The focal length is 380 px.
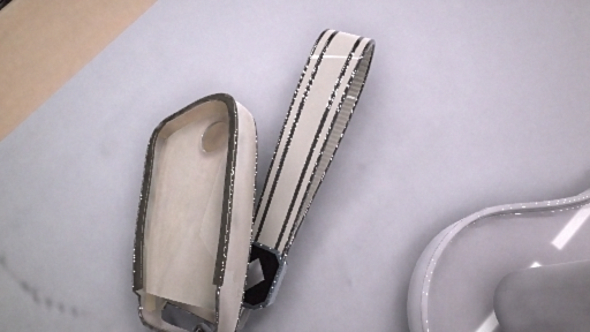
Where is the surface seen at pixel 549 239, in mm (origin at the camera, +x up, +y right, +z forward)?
(-20, 69, 102)

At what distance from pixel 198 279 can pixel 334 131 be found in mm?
63

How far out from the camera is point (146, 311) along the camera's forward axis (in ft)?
0.34

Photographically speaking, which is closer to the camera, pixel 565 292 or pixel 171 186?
pixel 565 292

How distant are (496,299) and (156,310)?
0.301 ft

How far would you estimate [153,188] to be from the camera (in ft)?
0.39

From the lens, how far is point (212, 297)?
90 mm

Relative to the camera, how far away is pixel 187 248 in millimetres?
98

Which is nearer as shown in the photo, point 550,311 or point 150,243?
point 550,311

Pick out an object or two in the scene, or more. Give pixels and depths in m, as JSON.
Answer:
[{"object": "cream car key case", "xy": [217, 225], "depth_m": 0.096}]

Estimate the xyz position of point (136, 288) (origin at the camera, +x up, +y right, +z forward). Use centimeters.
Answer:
(-3.4, -4.4, 10.4)

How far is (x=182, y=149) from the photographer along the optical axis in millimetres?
115

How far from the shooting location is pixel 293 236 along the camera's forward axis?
112mm

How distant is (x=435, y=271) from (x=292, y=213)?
0.04m

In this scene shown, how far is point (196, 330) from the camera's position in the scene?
0.318ft

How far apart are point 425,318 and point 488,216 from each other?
34 mm

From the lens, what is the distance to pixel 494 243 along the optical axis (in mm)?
103
